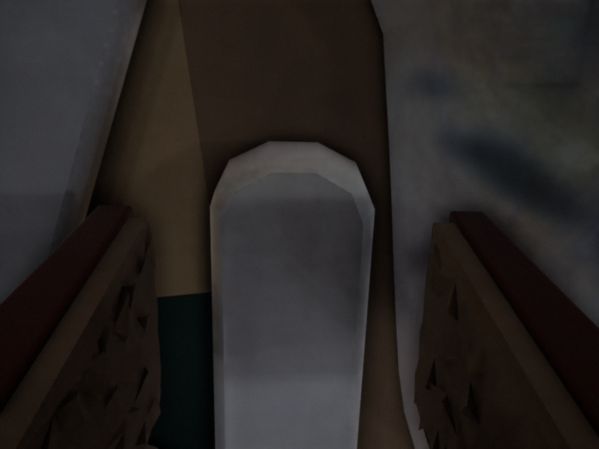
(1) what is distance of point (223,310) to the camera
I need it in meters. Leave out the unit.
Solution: 0.078
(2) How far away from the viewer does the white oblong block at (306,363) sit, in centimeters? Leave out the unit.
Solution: 8.1
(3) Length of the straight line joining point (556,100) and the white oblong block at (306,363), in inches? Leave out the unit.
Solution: 1.6
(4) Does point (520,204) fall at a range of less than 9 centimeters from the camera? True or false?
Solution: true
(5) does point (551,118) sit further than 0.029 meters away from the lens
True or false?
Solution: true
